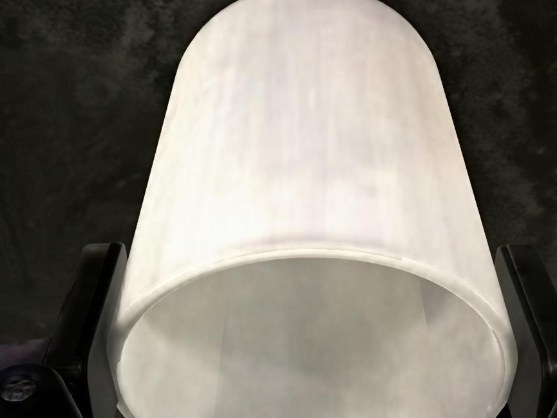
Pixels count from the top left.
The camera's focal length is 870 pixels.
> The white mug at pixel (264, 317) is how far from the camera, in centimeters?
That's 19.9 centimeters.
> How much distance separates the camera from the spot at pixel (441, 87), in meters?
Estimated at 0.187 meters.
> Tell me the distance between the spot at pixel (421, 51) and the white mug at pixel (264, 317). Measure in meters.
~0.069 meters
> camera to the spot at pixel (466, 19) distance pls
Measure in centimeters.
About 19.7 centimeters from the camera.
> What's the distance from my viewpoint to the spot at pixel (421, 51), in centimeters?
I'd say 18.6 centimeters.
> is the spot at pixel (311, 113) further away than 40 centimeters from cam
No
